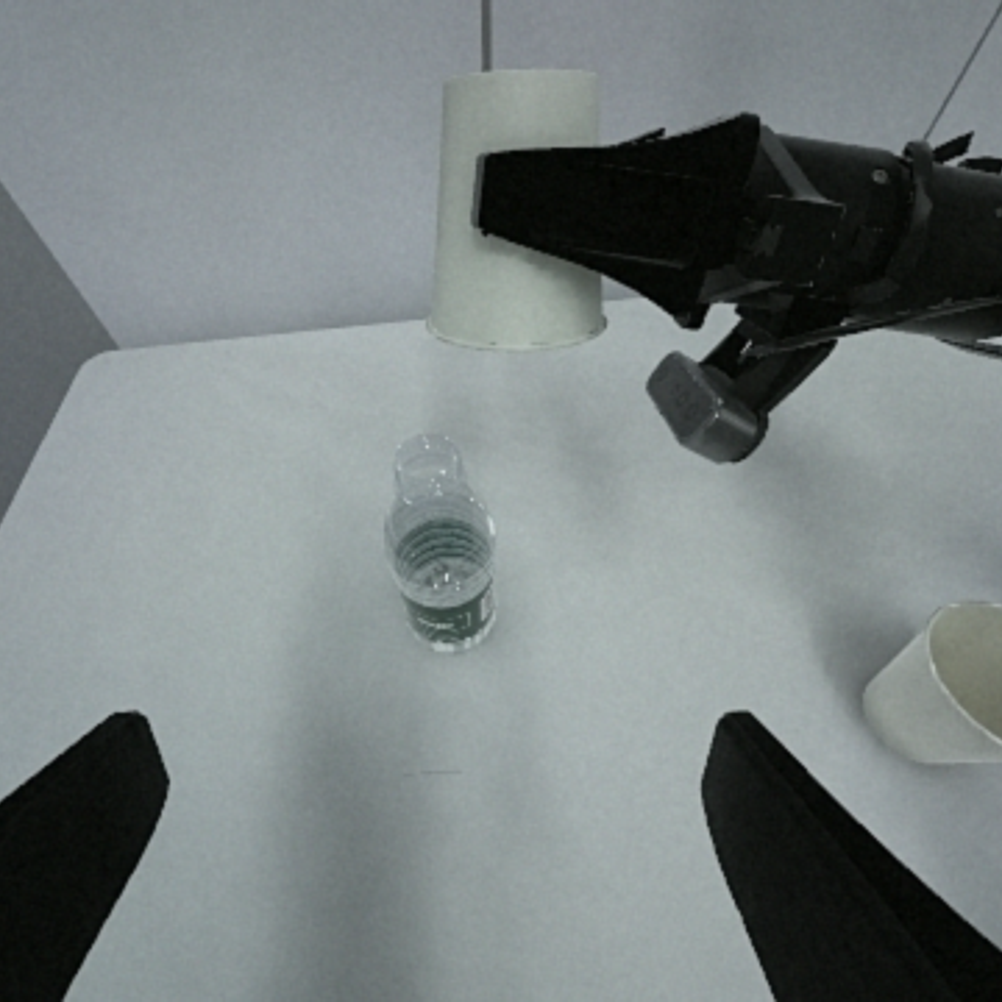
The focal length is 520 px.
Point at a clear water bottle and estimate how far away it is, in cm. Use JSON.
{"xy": [435, 491], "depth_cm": 22.1}
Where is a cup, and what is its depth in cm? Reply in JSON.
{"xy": [530, 296], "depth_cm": 18.3}
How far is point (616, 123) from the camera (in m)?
0.450
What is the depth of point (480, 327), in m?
0.191
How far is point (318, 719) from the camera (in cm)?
32.1
